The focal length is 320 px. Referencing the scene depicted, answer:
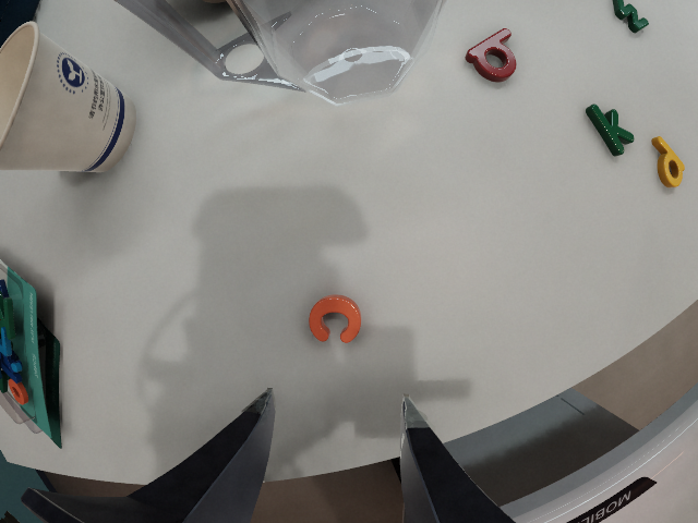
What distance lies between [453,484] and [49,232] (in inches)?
10.65

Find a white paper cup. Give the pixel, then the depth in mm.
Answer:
(39, 124), 80 mm

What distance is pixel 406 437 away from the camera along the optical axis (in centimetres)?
7.8

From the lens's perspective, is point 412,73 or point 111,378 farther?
point 111,378

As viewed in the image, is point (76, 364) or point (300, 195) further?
point (76, 364)

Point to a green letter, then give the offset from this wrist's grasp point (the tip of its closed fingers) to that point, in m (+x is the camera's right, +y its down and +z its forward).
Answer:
(606, 132), offset (0.141, -0.117, 0.021)

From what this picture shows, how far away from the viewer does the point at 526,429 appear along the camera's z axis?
423 millimetres

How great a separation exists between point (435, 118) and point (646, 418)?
5.433ft

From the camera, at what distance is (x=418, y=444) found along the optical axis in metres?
0.07

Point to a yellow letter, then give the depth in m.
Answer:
[663,168], 0.119 m

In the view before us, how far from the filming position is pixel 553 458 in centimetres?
33.3

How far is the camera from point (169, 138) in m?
0.15

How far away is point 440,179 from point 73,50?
294 mm

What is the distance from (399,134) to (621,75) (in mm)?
157

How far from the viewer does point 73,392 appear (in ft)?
0.55

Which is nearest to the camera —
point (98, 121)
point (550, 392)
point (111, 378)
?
point (98, 121)

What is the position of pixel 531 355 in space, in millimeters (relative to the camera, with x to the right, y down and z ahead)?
(94, 49, 141)

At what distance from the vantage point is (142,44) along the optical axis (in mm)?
143

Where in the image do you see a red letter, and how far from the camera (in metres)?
[494, 40], 0.122 metres

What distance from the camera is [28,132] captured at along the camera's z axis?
0.08m

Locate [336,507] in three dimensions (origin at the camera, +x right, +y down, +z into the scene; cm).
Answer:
(-4.8, 94.4, 97.4)
